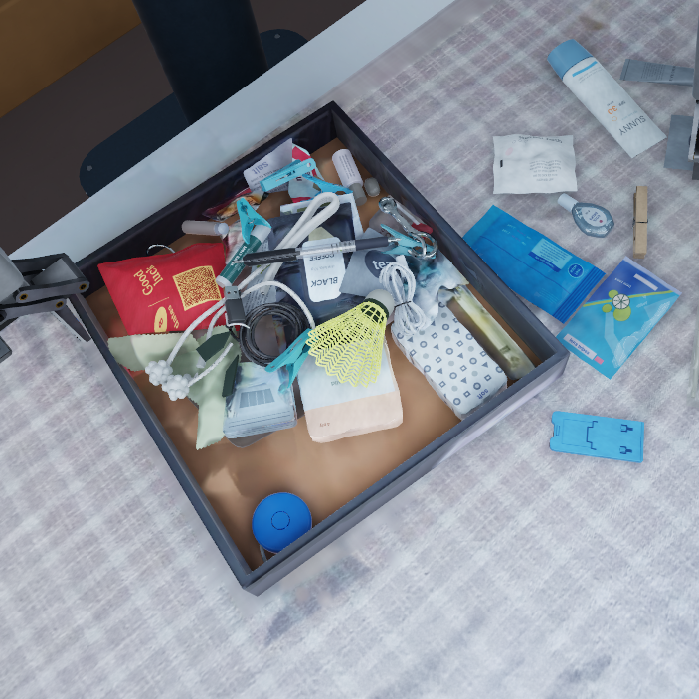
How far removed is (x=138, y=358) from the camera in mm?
704

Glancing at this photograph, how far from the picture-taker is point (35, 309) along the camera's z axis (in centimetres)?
53.3

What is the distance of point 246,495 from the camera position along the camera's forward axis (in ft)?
2.236

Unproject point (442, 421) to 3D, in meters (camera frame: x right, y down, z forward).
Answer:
(0.082, 0.063, 0.688)

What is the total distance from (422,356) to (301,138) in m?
0.271

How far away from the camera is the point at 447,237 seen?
28.22 inches

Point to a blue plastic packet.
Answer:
(504, 240)

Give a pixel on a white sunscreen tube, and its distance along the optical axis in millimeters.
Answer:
(637,125), 785 millimeters

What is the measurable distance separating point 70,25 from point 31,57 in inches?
4.69

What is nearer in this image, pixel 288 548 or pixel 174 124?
pixel 288 548

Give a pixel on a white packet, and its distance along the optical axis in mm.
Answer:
(537,160), 759 mm

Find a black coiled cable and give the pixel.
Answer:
[235,299]

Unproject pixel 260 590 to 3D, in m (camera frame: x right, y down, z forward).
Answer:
(-0.073, 0.196, 0.637)

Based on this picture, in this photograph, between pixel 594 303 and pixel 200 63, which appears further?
pixel 200 63

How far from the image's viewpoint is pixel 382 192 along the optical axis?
0.793m

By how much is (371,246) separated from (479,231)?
0.126 meters

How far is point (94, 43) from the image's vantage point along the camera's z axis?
1.913 meters

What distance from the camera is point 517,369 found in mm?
689

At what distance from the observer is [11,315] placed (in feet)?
1.713

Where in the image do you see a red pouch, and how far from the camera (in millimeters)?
(162, 277), 707 millimeters

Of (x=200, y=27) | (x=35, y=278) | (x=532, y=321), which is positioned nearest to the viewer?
(x=35, y=278)

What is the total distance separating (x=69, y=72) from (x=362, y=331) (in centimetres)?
163.3
